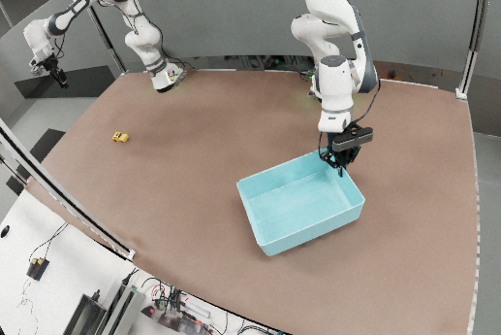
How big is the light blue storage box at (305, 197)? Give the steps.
True size: about 33.0 cm
Edge pixels: (249, 220), (351, 180)
Size in the image = sqrt((351 - 249)^2 + (220 - 180)^2) = 110 px
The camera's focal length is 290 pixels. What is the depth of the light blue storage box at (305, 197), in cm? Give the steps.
Distance from the camera = focal length * true size / size in the image = 290 * 33.0 / 110 = 87.0 cm
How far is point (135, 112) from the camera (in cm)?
159.4
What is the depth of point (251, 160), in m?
1.148
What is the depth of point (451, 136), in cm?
103.1
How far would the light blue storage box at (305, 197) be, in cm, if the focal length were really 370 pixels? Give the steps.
Distance from the camera = focal length * true size / size in the image = 370 * 33.0 / 110 = 111.0 cm
